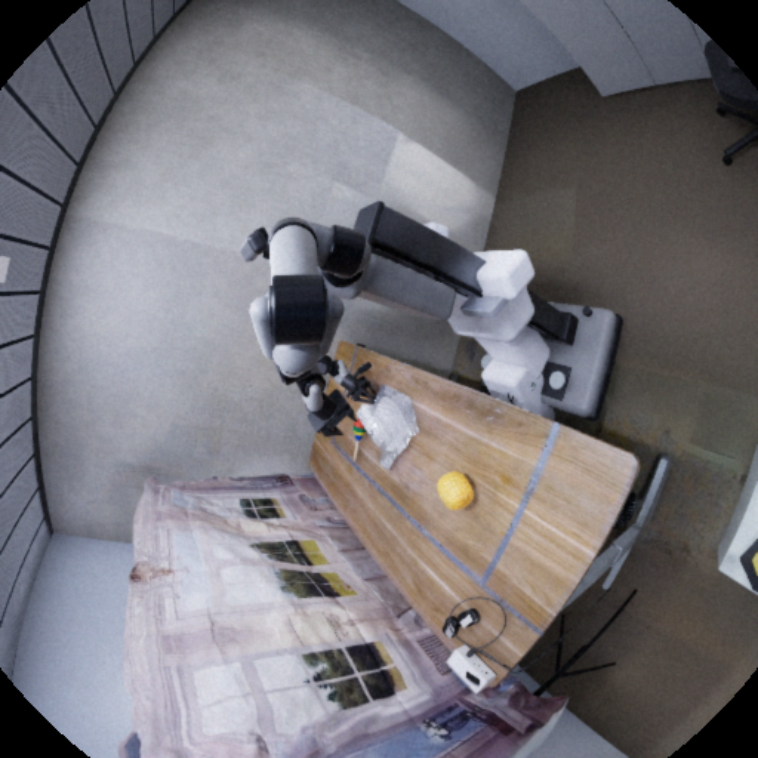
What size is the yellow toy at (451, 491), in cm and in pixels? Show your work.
True size ≈ 8.1 cm
Edge pixels: (441, 497), (469, 483)
Size in the image = sqrt((469 - 441)^2 + (497 - 483)^2) = 31 px
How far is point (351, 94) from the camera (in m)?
1.344
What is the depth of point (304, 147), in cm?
134.0
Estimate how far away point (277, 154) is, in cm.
129.2
